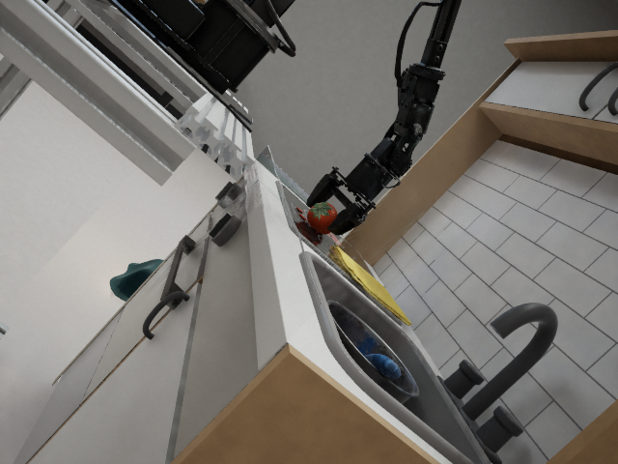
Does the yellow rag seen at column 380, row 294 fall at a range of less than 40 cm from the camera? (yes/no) no
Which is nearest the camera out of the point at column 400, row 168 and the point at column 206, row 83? the point at column 206, row 83
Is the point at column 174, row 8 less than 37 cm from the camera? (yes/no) no
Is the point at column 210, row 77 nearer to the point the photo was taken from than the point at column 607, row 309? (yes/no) no
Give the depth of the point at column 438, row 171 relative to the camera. around 92.9 cm
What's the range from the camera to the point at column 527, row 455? around 47.4 cm
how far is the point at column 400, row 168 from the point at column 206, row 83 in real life around 28.5 cm
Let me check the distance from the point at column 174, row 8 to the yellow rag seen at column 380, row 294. around 40.7 cm
